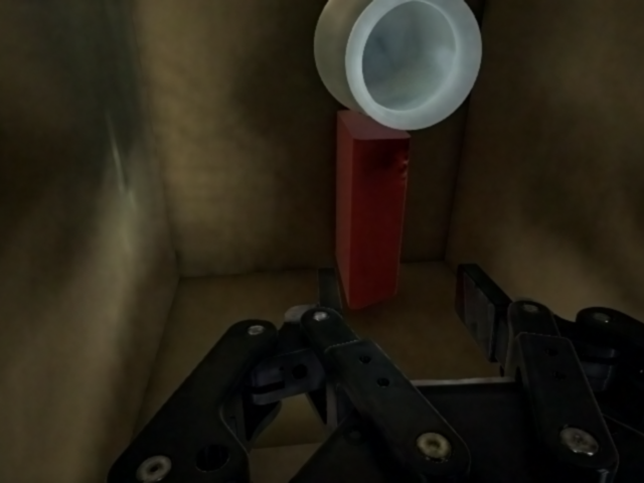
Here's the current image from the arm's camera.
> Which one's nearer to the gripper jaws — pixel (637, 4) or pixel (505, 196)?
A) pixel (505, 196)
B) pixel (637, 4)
A
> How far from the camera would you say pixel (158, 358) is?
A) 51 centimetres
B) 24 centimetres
B
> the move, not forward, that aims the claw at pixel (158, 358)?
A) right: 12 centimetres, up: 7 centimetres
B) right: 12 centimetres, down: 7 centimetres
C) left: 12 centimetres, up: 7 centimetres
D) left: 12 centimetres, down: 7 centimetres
D
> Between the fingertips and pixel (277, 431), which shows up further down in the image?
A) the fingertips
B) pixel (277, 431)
B
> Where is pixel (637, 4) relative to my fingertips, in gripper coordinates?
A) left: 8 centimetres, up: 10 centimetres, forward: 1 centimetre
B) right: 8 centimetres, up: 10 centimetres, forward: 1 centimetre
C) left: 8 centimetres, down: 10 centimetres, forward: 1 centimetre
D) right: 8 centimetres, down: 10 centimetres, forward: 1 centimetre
B
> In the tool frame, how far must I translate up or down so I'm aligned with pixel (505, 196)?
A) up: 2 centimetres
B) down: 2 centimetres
A
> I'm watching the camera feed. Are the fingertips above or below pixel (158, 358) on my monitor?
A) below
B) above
B
